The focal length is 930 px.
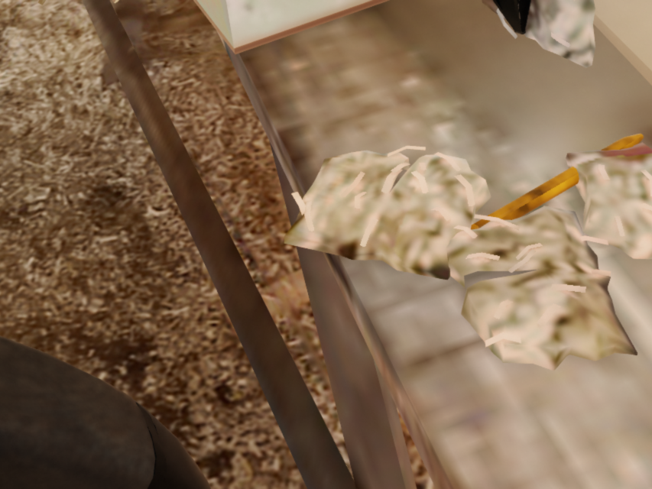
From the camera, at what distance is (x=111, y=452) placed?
1.893 feet

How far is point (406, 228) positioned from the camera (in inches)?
15.58

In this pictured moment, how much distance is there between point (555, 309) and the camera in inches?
14.11

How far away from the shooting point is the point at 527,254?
375 millimetres

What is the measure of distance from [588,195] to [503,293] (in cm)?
7.3

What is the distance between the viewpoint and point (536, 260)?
1.231 feet

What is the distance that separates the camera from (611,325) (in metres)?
0.359

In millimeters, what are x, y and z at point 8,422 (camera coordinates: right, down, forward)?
(-176, 99, 517)

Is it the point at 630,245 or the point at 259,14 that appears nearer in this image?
the point at 630,245

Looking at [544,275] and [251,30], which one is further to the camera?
[251,30]

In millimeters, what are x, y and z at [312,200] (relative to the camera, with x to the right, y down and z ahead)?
(-6, -19, 409)

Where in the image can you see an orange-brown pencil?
[556, 189]

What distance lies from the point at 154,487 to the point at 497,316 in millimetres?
343

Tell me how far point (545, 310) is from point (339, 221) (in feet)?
0.314

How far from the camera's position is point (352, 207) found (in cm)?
40.4

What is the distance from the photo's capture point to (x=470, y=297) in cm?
36.7

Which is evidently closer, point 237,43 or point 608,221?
point 608,221

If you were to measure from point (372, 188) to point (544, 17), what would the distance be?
102 millimetres
